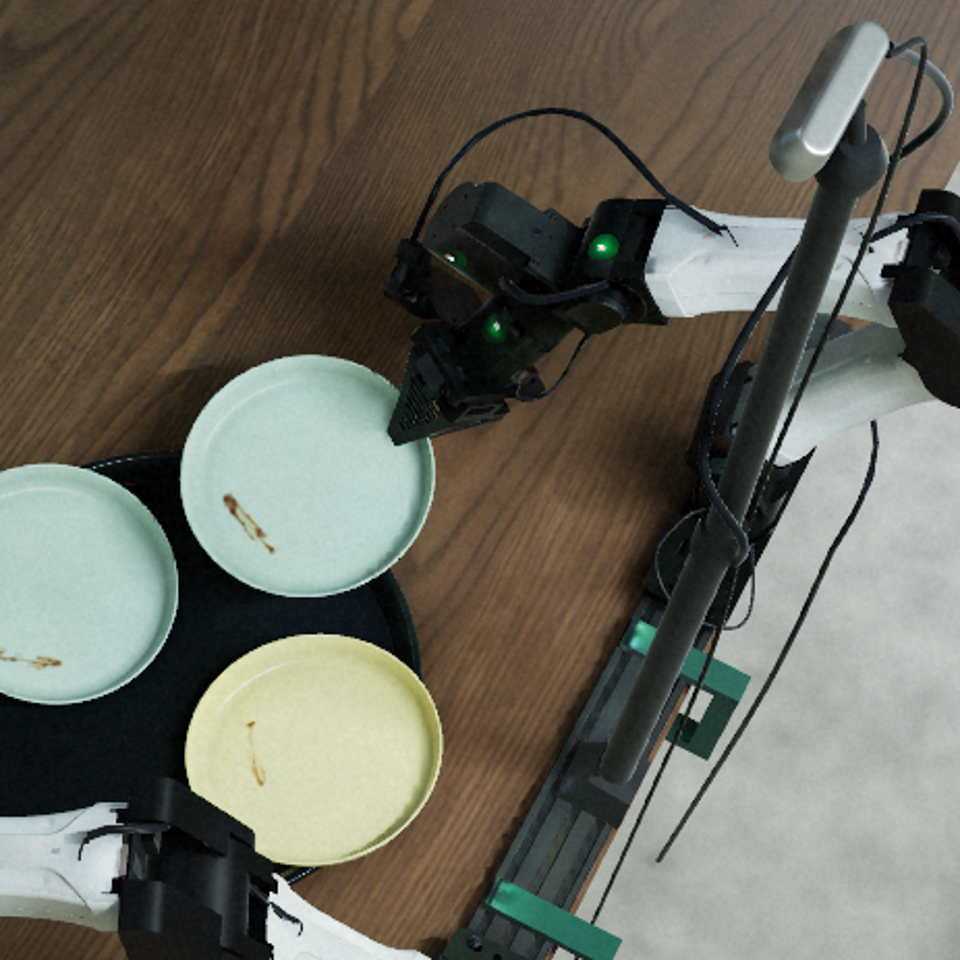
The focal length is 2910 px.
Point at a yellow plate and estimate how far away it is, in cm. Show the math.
Location: (351, 768)
Opposite edges: (232, 663), (403, 829)
Size in the image = √((403 − 232)² + (829 − 663)²) = 238 px
Real size ≈ 17.9 cm
Distance from the camera = focal length × real size ÷ size in the image = 2910 × 17.9 ÷ 238 = 218.9 cm
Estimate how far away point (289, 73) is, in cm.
240.2
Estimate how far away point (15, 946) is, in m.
2.035
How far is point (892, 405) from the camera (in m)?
1.999
